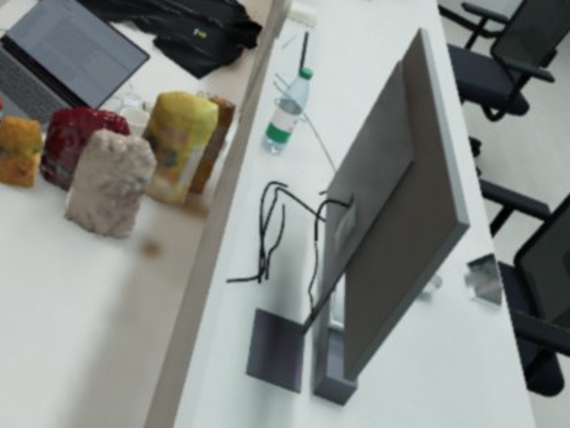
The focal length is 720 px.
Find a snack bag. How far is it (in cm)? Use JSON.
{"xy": [129, 169], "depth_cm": 128.8}
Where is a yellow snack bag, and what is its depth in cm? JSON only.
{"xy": [182, 148], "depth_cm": 142.4}
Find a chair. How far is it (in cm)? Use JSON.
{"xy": [554, 289], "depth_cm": 201.6}
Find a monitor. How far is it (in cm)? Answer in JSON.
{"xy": [393, 155], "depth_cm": 119.2}
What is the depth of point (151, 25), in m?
2.132
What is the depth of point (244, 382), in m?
1.222
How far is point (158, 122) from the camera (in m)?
1.411
